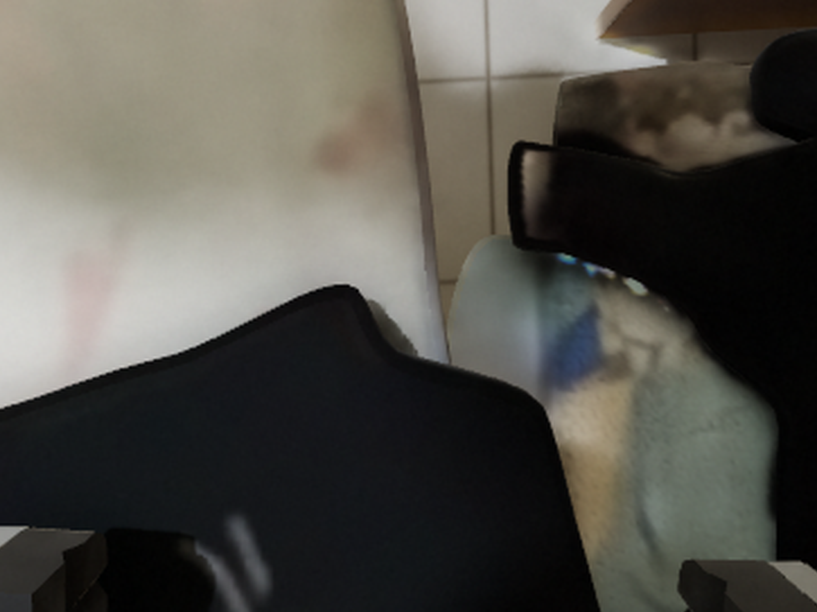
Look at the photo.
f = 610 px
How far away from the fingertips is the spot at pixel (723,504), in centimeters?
14.2 cm

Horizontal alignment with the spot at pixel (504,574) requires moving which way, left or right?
right

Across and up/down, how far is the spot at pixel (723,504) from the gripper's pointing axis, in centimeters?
9.9 cm right and 3.1 cm down

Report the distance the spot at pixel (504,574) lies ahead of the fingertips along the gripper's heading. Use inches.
0.3 in

